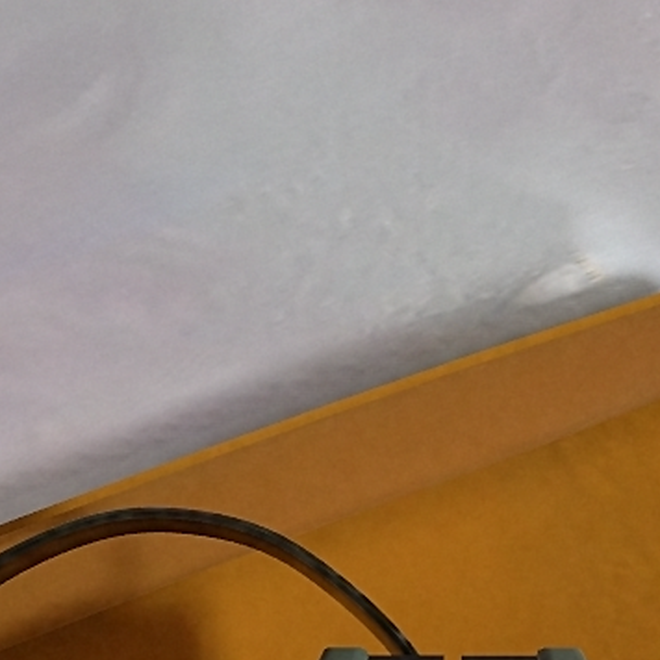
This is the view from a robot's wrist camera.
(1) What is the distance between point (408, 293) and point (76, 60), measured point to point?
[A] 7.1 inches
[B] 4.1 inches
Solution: B
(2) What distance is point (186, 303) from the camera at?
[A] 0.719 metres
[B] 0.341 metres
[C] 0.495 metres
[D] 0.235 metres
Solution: D
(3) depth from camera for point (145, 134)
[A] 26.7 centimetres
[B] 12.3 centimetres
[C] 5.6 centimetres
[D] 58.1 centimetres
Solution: A
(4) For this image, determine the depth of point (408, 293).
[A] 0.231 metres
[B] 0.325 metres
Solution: A
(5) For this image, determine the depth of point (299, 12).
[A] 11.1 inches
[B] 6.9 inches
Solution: A
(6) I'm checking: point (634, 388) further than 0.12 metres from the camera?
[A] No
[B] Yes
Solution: B
